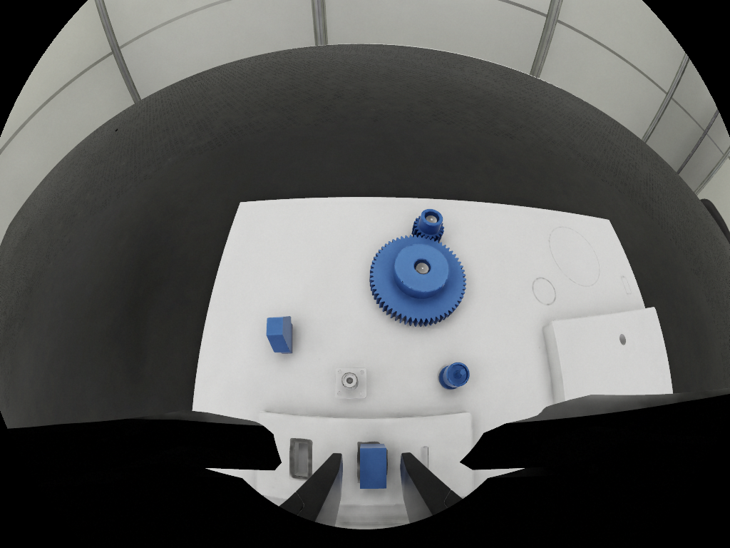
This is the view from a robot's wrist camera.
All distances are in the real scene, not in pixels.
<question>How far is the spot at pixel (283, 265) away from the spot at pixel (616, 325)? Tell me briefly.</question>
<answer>Around 25.7 centimetres, point to point.</answer>
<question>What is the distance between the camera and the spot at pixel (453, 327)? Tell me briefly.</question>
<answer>Depth: 15.8 centimetres.</answer>
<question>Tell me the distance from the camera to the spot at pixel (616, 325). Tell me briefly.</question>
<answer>Maybe 13.9 centimetres.</answer>
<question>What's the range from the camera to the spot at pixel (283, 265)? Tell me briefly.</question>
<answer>Around 18.0 centimetres.</answer>
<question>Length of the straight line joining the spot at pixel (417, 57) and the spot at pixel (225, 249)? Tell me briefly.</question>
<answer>Just about 53.8 centimetres.</answer>
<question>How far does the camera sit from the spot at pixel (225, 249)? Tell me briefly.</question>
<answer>Roughly 18.7 centimetres.</answer>
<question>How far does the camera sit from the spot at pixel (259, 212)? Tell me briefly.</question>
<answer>About 20.4 centimetres.</answer>
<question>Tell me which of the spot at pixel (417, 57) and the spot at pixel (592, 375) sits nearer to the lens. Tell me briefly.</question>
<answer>Pretty sure it's the spot at pixel (592, 375).</answer>
